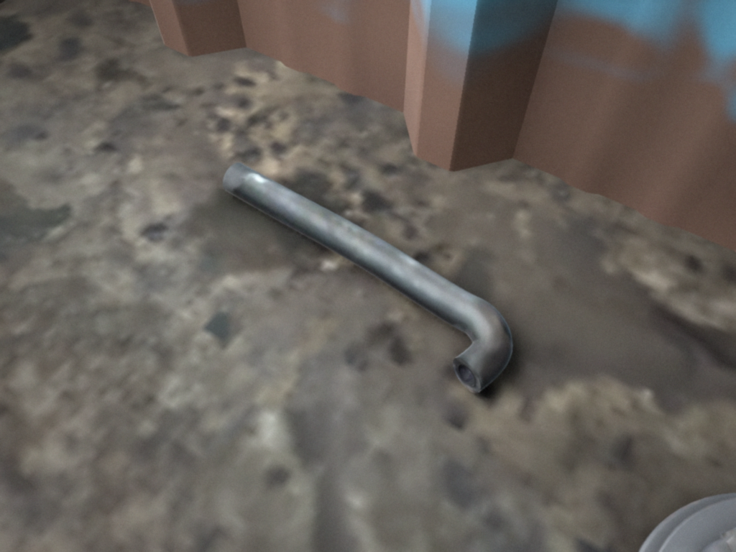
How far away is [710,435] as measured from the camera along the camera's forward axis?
0.817 ft

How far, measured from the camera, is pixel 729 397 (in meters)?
0.259

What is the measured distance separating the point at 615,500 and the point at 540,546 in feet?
0.125

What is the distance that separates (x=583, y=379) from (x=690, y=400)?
1.87 inches

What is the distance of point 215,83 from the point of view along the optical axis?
15.11 inches

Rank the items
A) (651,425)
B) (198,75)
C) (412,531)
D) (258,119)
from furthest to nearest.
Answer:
(198,75) > (258,119) > (651,425) > (412,531)

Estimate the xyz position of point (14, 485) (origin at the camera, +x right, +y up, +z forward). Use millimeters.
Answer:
(-146, -86, 235)

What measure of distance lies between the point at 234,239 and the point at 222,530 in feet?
0.482

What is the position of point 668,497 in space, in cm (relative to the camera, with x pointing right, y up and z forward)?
(12.4, -9.1, 23.4)

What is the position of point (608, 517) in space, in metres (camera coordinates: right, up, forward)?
(0.097, -0.097, 0.229)

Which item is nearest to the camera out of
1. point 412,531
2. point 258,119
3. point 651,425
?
point 412,531

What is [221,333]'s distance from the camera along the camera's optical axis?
275 mm

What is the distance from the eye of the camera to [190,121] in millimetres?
362

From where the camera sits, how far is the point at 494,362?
249 millimetres

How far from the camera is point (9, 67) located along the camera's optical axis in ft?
1.285

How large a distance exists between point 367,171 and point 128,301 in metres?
0.151

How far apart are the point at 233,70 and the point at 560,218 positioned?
240mm

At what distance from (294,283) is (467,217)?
0.104 meters

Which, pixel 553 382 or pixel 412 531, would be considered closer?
pixel 412 531

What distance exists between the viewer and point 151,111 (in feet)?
1.205

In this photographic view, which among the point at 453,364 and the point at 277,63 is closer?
the point at 453,364

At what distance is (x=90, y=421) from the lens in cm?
25.0

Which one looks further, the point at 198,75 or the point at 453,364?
the point at 198,75
